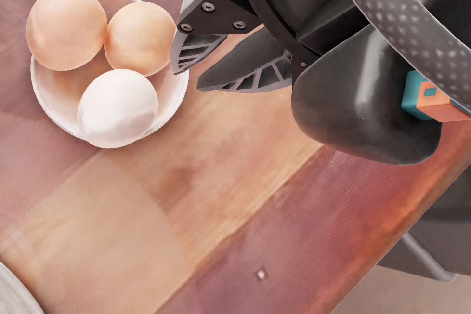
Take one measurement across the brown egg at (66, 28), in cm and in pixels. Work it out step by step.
True size ≈ 4.7 cm
Endpoints: (26, 28), (107, 28)
Apparent size = 107 - 26 = 81 px
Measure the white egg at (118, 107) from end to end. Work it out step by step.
True size ≈ 5.4 cm
Endpoints: (86, 140), (147, 78)
Apparent size = √((147 - 86)² + (140 - 78)²) = 87 px
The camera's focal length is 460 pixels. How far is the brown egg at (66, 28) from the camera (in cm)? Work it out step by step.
Distance = focal length × true size / apparent size = 460 × 4.7 / 81 = 26.7 cm
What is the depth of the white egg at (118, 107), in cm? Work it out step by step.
Distance = focal length × true size / apparent size = 460 × 5.4 / 87 = 28.6 cm
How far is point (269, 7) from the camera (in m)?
0.153
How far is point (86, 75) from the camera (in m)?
0.336
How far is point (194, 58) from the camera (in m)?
0.228
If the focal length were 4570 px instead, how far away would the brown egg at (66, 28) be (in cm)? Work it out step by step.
Distance = focal length × true size / apparent size = 4570 × 4.7 / 81 = 265.2 cm
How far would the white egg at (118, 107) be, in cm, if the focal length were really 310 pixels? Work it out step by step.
Distance = focal length × true size / apparent size = 310 × 5.4 / 87 = 19.2 cm
